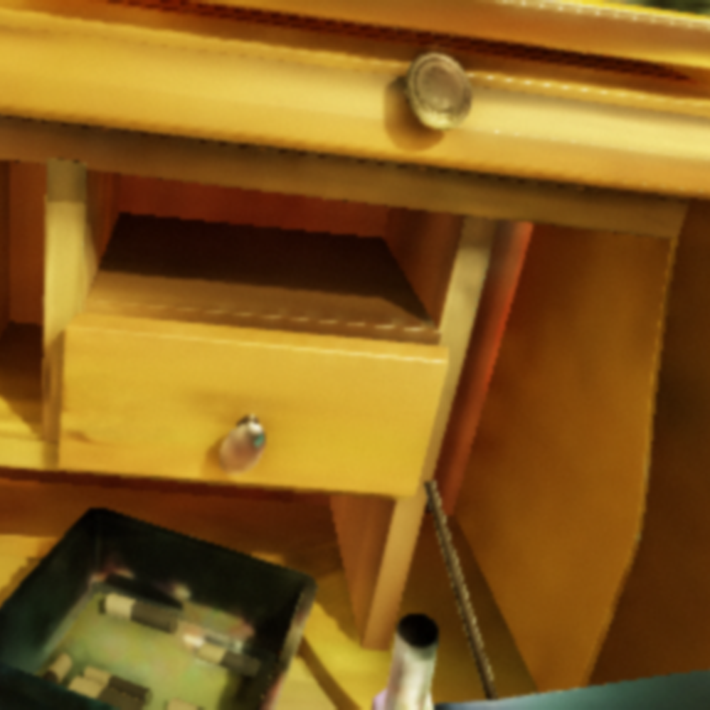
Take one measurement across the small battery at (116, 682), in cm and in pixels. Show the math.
True size ≈ 4.5 cm
Edge pixels: (86, 669), (152, 699)
Apparent size = √((152 − 86)² + (699 − 669)²) = 72 px
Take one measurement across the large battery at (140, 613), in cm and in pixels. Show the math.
True size ≈ 5.1 cm
Edge pixels: (106, 602), (177, 625)
Apparent size = √((177 − 106)² + (625 − 602)²) = 75 px
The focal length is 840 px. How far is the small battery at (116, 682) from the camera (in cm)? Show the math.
Depth = focal length × true size ÷ apparent size = 840 × 4.5 ÷ 72 = 52.5 cm
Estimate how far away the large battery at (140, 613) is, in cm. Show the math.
Depth = focal length × true size ÷ apparent size = 840 × 5.1 ÷ 75 = 57.1 cm
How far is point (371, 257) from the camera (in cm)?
56.8
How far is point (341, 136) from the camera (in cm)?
36.6
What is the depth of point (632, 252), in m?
0.480
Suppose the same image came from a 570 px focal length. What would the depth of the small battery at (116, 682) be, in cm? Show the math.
Depth = focal length × true size ÷ apparent size = 570 × 4.5 ÷ 72 = 35.6 cm
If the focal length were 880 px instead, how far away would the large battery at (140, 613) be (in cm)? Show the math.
Depth = focal length × true size ÷ apparent size = 880 × 5.1 ÷ 75 = 59.8 cm
